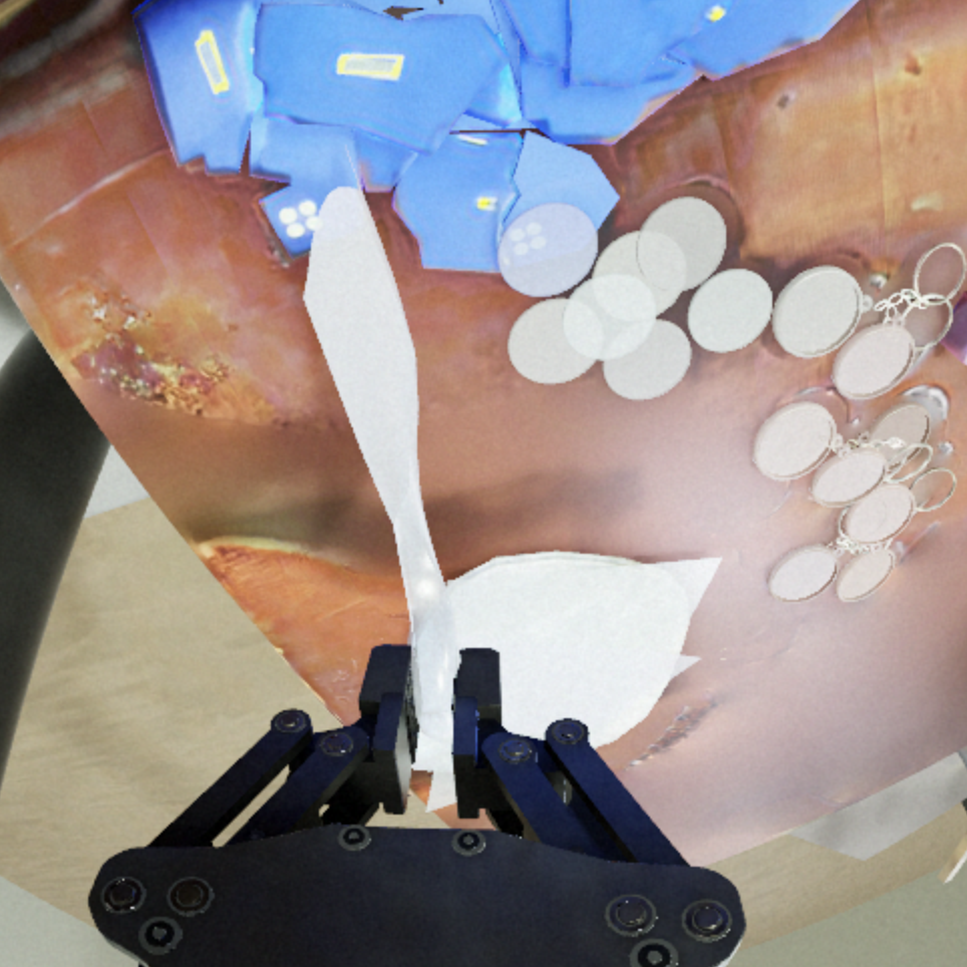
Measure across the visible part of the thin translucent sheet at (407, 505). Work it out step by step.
Physical size: about 9.2 cm
Edges: (325, 198), (454, 677)
Apparent size = sqrt((454 - 325)^2 + (677 - 198)^2) = 496 px
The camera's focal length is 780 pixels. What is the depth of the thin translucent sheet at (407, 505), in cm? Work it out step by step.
Depth = focal length * physical size / apparent size = 780 * 9.2 / 496 = 14.5 cm
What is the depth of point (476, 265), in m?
0.27
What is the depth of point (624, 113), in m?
0.25
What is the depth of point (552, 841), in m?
0.10
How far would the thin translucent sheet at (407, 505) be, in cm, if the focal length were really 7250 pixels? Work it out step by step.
Depth = focal length * physical size / apparent size = 7250 * 9.2 / 496 = 134.5 cm
